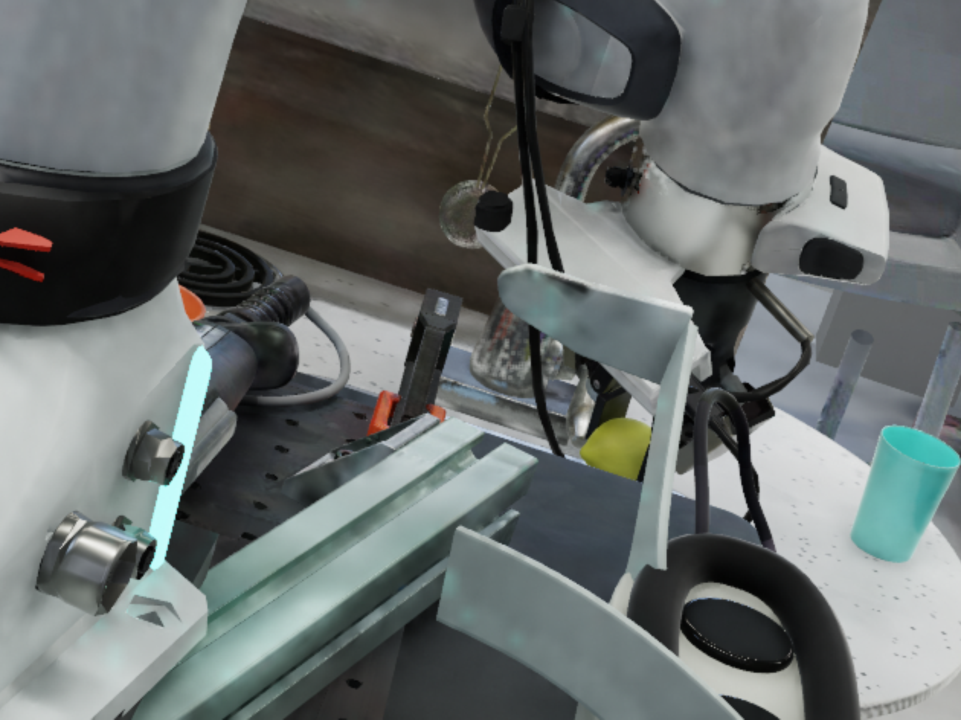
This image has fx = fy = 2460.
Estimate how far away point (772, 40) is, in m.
1.08
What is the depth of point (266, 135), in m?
1.53
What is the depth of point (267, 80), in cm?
152.1
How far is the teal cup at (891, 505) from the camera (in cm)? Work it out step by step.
Physical span ≈ 7.9 cm
Edge pixels: (868, 553), (928, 433)
Span in pixels = √((928 − 868)² + (553 − 433)²) = 134 px
Depth = focal length × physical span / span in pixels = 2460 × 7.9 / 134 = 145.0 cm
